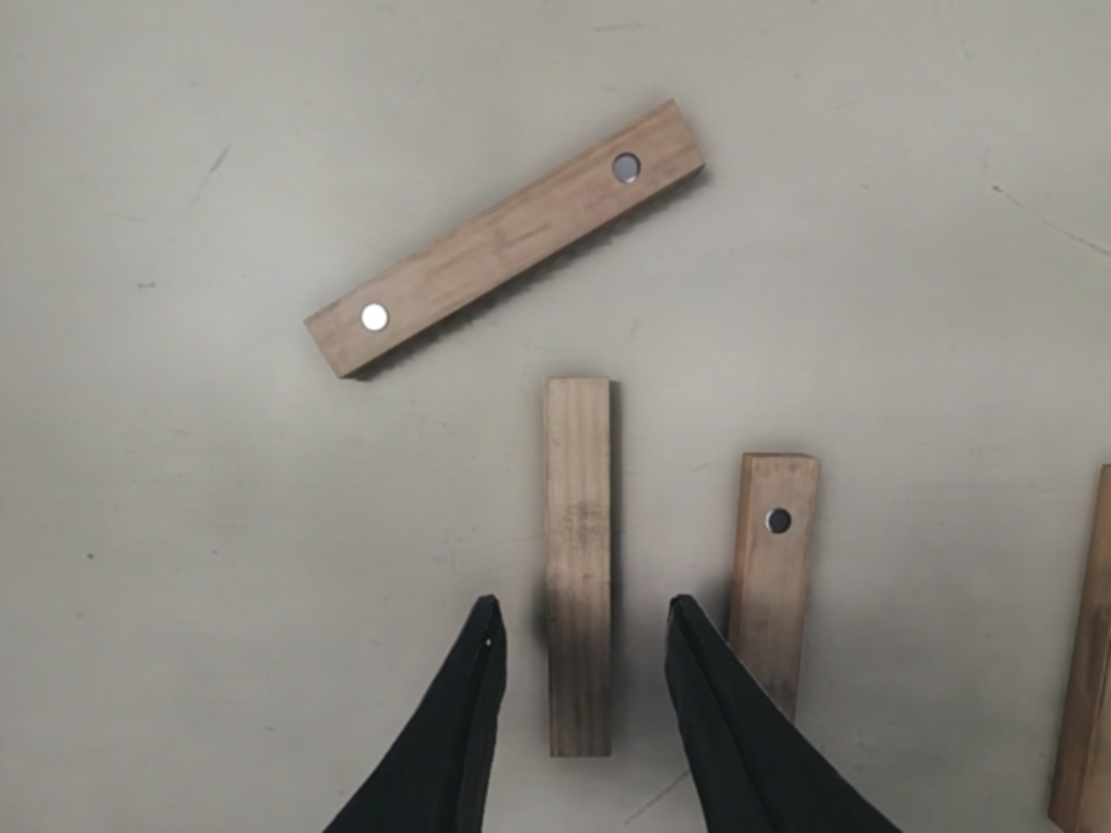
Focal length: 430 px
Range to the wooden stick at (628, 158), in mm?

about 106 millimetres

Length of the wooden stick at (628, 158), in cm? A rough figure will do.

about 11 centimetres

